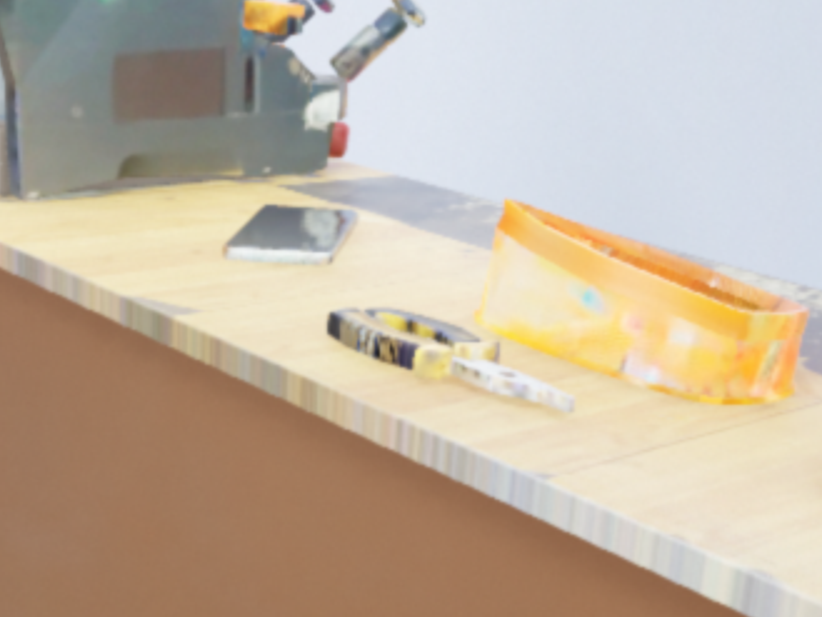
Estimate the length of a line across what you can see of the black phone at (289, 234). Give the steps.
Physical size ~ 7.9 cm
Edge pixels: (237, 231), (349, 238)
Size in pixels = sqrt((349 - 237)**2 + (238 - 231)**2) = 112 px
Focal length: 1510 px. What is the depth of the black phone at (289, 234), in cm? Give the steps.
Distance from the camera = focal length * physical size / size in pixels = 1510 * 7.9 / 112 = 106.5 cm
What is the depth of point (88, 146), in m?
1.183
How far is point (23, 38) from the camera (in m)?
1.122
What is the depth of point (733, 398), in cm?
79.5
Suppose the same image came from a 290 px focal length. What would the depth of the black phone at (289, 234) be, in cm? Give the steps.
Distance from the camera = focal length * physical size / size in pixels = 290 * 7.9 / 112 = 20.5 cm
